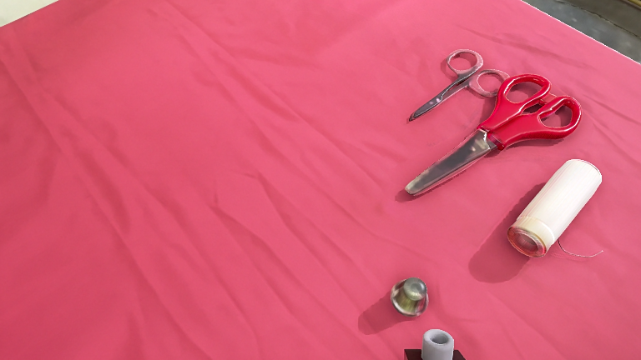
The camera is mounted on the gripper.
What distance separates the small silver scissors at (424, 108) from the camera (cm)? approximately 28.2 centimetres
What's the camera depth reading for the white thread spool at (533, 243) (cm)? approximately 22.7 centimetres
Quick one: depth of point (117, 337) (cm)? approximately 20.6 centimetres
If I'm looking through this camera, how far away is the thimble at (404, 293) (cm)? approximately 20.2 centimetres
